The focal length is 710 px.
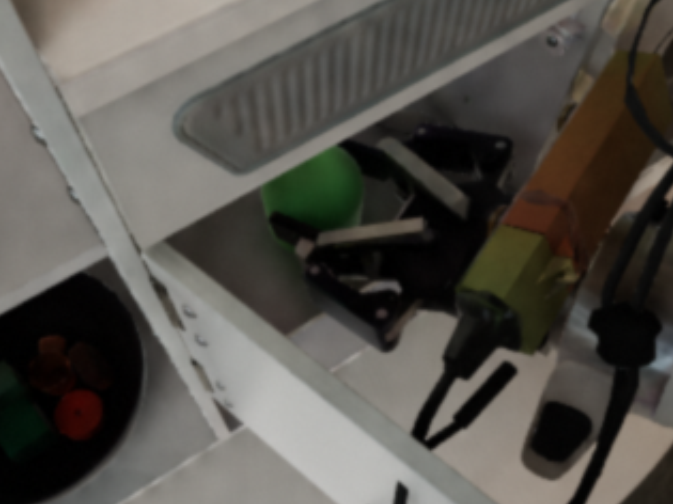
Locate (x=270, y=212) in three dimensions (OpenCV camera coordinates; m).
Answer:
(-0.040, -0.023, 0.418)

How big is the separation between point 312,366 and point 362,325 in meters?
0.125

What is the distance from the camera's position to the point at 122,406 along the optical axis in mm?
503

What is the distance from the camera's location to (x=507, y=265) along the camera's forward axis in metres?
0.251

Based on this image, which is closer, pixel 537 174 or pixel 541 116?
pixel 537 174

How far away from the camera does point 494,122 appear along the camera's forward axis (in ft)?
1.498

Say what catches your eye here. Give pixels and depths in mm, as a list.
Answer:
- red spool [73,408]: 496 mm
- green block [18,434]: 474 mm

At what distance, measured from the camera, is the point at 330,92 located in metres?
0.240

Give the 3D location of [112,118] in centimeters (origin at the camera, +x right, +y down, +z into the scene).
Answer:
(-6.1, -3.6, 19.1)

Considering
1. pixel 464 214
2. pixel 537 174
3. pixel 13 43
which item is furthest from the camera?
pixel 464 214

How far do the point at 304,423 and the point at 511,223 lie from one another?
0.112 metres

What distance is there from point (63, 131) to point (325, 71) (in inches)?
3.29

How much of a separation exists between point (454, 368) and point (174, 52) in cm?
14.0

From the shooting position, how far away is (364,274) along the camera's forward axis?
394mm

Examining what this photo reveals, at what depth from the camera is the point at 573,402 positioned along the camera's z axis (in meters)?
0.322

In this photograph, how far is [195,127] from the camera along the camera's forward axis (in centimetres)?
21.2

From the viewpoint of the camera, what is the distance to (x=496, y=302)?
242 millimetres

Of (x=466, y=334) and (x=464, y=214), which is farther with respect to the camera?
(x=464, y=214)
